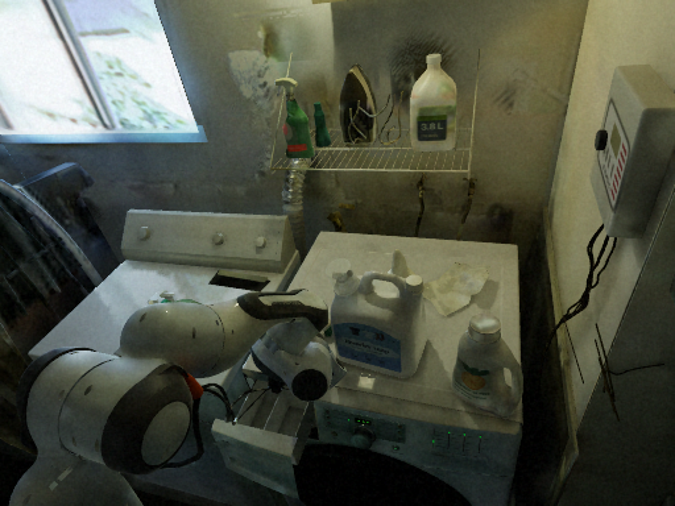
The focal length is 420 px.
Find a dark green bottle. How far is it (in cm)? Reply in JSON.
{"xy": [323, 141], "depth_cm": 149.4}
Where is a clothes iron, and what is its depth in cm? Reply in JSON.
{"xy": [357, 123], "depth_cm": 141.5}
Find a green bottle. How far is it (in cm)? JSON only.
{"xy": [299, 132], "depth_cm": 139.5}
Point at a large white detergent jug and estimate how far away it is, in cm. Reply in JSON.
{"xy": [373, 316], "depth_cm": 93.6}
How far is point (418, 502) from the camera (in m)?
1.037
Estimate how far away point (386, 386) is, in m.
1.007
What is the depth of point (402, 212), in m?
1.776
